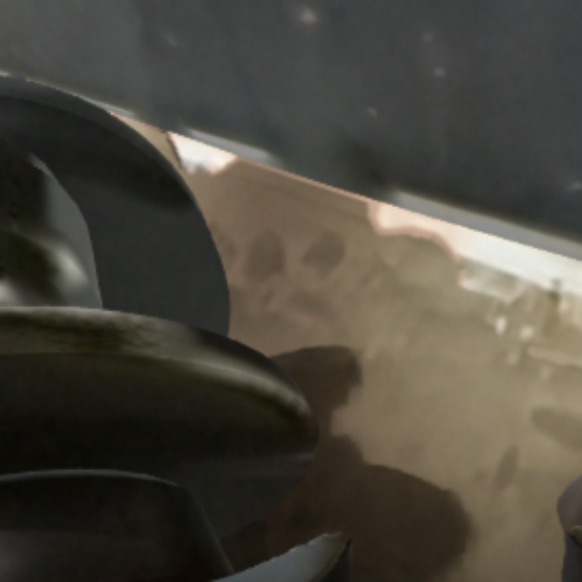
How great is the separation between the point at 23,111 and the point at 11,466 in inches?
1.94

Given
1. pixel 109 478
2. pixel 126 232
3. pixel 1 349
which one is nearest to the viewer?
pixel 1 349

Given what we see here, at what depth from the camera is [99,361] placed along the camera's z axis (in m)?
0.056

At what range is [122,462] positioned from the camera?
0.245 ft

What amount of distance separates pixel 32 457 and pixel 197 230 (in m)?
0.056

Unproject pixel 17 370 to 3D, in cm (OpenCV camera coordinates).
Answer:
(-2.6, 0.8, 5.1)

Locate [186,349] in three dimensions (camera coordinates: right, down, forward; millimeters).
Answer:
(-12, 7, 63)

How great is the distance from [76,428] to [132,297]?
0.049m

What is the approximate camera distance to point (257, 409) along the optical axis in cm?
7.6

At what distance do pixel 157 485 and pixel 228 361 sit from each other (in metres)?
0.025

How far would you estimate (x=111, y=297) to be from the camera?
0.109 metres

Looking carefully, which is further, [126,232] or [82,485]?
[126,232]

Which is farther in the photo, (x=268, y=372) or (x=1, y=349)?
(x=268, y=372)

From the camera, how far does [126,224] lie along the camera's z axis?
0.333ft

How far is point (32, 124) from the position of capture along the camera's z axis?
0.264ft

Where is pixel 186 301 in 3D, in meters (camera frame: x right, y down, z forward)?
(-0.021, 0.002, 0.114)

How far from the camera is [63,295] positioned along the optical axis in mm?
73

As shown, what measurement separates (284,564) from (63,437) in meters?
0.029

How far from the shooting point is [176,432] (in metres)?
0.073

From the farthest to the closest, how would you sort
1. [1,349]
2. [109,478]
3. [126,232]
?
[126,232]
[109,478]
[1,349]

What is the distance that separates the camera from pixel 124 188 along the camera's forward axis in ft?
0.315
